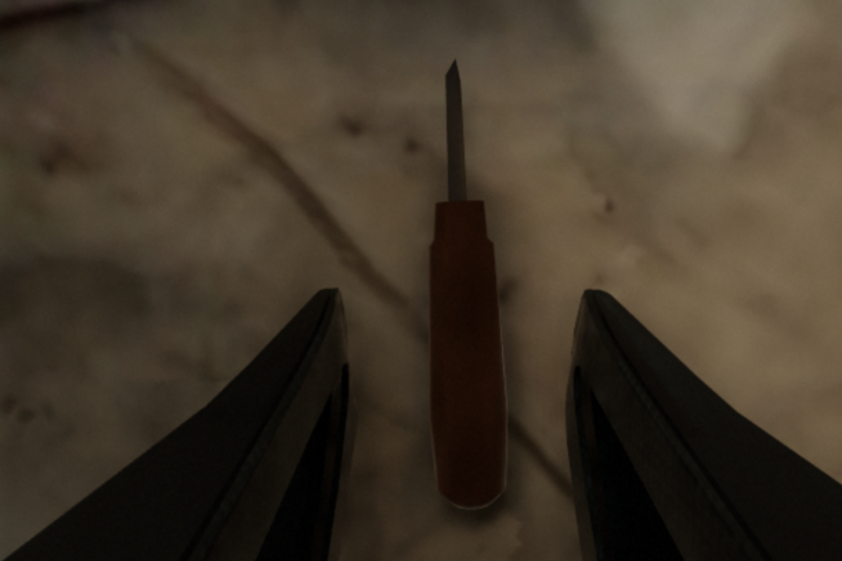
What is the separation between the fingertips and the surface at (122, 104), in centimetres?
6.8
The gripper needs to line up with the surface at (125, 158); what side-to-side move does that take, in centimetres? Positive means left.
5.8
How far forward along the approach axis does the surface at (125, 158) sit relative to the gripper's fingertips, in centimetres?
2.2
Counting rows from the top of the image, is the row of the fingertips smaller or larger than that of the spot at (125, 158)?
larger
